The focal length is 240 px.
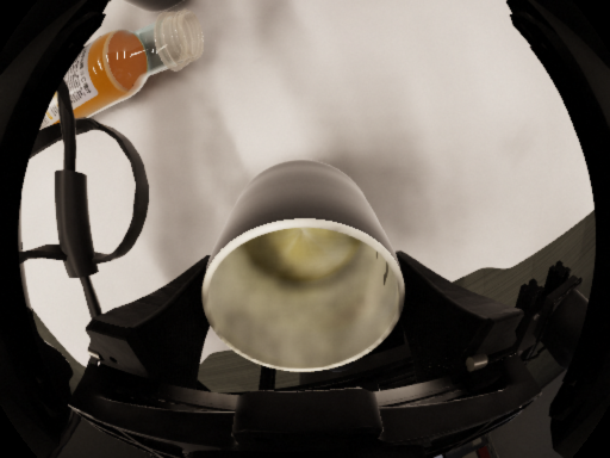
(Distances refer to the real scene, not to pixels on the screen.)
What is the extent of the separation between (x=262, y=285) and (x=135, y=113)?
0.165m

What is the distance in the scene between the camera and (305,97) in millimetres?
143

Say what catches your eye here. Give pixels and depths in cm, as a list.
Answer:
- mug (294, 221): 7.3 cm

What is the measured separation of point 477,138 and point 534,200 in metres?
0.112

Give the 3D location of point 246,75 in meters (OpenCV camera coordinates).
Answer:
(-0.039, -0.102, 0.136)

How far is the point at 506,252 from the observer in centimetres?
19.6

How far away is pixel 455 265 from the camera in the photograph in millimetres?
200

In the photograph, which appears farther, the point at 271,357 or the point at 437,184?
the point at 437,184

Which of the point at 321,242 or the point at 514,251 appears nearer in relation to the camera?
the point at 321,242

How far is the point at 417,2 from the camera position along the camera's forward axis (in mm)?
108

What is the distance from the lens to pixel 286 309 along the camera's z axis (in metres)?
0.151

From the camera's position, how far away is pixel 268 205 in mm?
85

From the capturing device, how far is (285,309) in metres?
0.151

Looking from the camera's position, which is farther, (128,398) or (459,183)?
(459,183)

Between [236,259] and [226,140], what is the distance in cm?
8.1

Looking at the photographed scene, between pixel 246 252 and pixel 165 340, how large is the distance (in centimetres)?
10.5

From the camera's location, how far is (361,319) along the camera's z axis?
4.81 inches

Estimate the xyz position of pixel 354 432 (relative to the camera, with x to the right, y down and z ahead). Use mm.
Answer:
(6, 25, 22)
